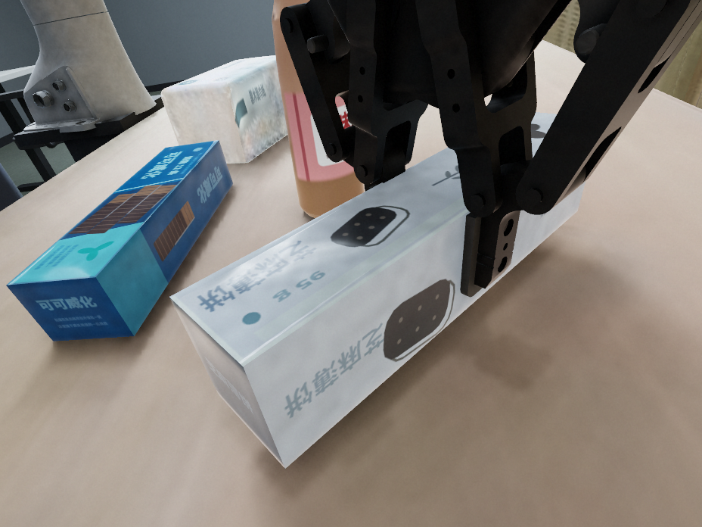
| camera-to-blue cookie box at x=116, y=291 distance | 8.3 in |
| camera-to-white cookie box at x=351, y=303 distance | 4.5 in |
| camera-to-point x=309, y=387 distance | 4.5 in |
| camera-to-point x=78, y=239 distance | 9.4 in |
